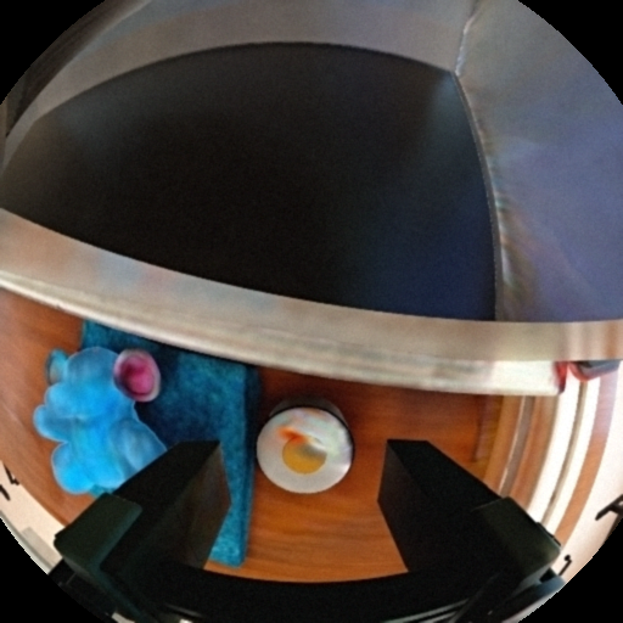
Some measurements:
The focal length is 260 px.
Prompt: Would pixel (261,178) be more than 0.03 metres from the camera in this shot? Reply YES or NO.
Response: YES

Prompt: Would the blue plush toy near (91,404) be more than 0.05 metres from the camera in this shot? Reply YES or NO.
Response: YES

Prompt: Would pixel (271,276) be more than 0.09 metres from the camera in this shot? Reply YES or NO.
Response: NO

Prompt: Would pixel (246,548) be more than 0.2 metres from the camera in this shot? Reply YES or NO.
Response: NO

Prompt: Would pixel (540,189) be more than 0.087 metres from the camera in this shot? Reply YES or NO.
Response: NO

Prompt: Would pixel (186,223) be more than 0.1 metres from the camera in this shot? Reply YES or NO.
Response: NO

